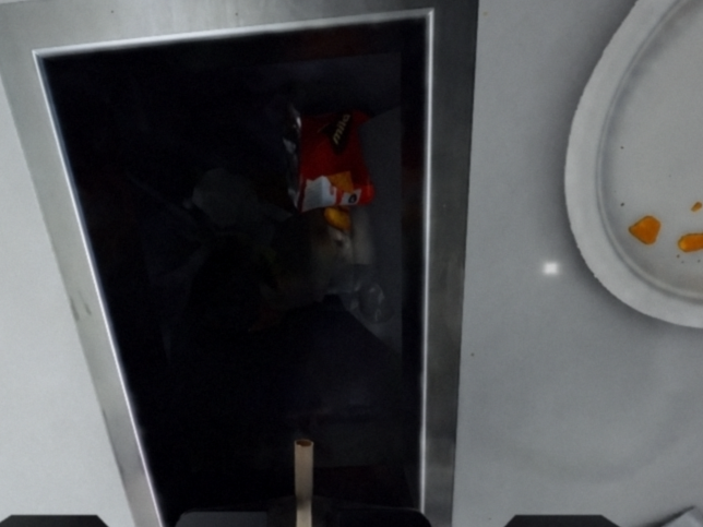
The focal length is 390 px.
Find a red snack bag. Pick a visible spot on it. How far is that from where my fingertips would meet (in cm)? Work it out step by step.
Where the fingertips would meet: at (306, 504), depth ≈ 18.8 cm
Red snack bag: at (329, 142), depth ≈ 44.2 cm
Forward = object depth - fingertip depth = 44.2 - 18.8 = 25.4 cm
Right of the fingertips ≈ 2.6 cm
Down from the fingertips ≈ -27.6 cm
Straight-line distance = √(forward² + right² + down²) = √(25.4² + 2.6² + (-27.6)²) = 37.6 cm
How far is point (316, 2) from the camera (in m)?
0.145
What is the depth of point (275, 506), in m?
0.132
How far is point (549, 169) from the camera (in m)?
0.162
